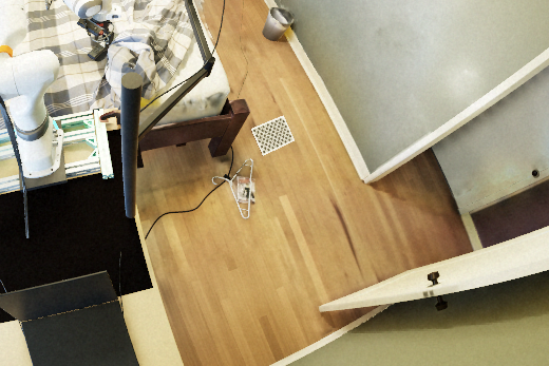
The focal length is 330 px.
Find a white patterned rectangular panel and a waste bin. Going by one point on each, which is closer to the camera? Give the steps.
White patterned rectangular panel: at (273, 129), depth ≈ 225.1 cm
Waste bin: at (271, 30), depth ≈ 254.2 cm
Comparison: 225.1 < 254.2
Answer: white patterned rectangular panel
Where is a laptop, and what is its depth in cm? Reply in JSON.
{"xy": [57, 349], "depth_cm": 80.2}
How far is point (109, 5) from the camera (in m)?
1.105
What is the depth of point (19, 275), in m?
0.845
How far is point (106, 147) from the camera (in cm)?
106.3
